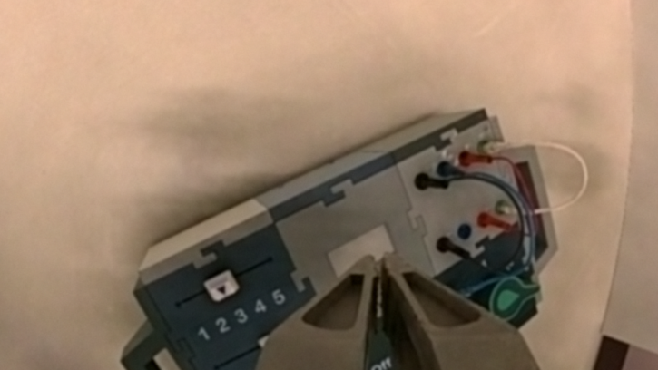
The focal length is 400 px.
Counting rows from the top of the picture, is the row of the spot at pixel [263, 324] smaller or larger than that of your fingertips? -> larger
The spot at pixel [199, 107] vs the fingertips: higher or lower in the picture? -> higher
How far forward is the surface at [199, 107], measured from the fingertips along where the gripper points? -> 20.9 cm
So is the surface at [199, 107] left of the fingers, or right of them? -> left
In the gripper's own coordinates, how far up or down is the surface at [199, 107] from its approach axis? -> up 1.0 cm
